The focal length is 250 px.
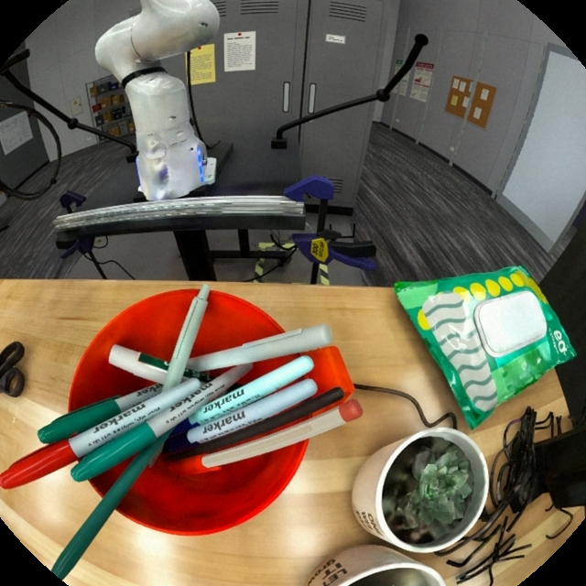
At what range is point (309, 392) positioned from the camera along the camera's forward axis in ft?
0.350

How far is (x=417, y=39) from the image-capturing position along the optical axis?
0.960 ft

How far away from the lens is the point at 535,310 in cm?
20.2

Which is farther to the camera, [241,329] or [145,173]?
[145,173]

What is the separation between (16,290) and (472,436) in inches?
25.12

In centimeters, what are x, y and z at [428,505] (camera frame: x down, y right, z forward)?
(12.2, 7.8, 9.4)

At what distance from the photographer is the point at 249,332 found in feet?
0.542

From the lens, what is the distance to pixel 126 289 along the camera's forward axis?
255 millimetres

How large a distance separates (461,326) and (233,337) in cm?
21.1

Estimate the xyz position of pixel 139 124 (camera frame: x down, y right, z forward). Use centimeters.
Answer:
(-30.2, -27.4, 32.5)

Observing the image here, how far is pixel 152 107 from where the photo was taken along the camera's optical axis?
0.304 m

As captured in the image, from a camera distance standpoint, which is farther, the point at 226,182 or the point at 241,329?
the point at 226,182

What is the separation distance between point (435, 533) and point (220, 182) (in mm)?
651

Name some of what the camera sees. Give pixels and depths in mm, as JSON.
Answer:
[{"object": "whitish pen", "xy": [298, 434], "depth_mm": 94}, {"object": "pale grey pen", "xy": [292, 346], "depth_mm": 118}, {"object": "green packet", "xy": [504, 316], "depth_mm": 204}, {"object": "white plant pot", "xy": [413, 515], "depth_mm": 90}, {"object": "dark green writing utensil", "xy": [127, 482], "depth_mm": 77}]

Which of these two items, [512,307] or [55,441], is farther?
[512,307]

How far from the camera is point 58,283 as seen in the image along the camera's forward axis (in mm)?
255

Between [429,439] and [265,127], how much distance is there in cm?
115.0

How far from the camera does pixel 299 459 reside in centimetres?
9.4
